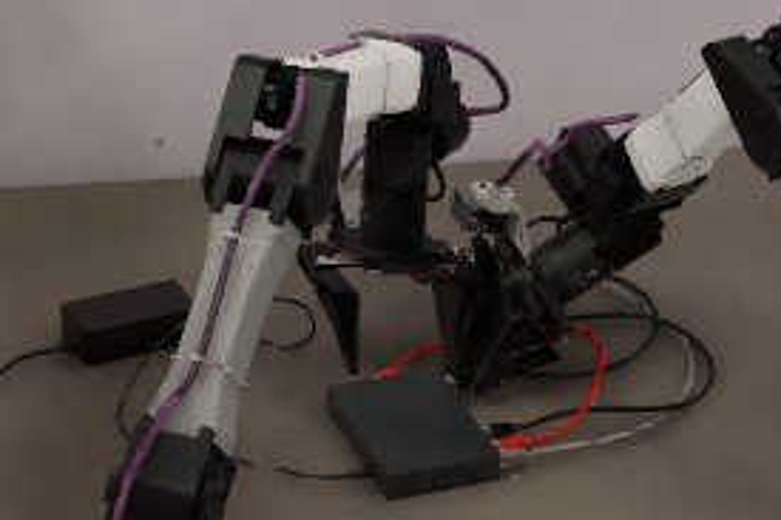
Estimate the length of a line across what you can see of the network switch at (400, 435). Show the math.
Real size ≈ 10.9 cm
Edges: (349, 445), (476, 421)
Size in pixels = √((476 − 349)² + (445 − 421)²) = 129 px
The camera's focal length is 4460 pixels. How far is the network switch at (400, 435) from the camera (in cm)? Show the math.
Distance from the camera = focal length × real size ÷ size in pixels = 4460 × 10.9 ÷ 129 = 376.9 cm
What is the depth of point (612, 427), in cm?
381.0
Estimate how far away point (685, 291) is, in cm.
403.3
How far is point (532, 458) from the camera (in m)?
3.737
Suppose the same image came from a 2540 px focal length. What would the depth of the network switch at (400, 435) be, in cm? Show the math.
Distance from the camera = focal length × real size ÷ size in pixels = 2540 × 10.9 ÷ 129 = 214.6 cm
